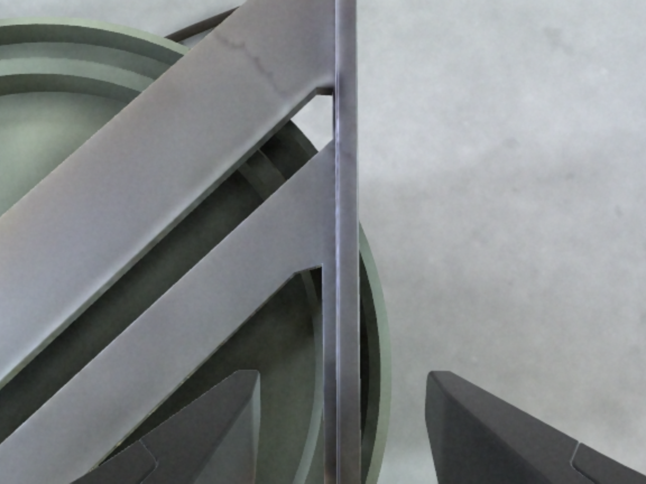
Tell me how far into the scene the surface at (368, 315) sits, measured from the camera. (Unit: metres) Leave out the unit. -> 0.129
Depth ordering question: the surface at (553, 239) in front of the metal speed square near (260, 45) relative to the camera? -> No
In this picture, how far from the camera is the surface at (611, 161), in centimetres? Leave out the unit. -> 37.6
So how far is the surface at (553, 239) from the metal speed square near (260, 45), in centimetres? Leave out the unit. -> 29.5
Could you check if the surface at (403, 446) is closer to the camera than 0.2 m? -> No
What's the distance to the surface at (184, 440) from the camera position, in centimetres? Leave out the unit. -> 7.4
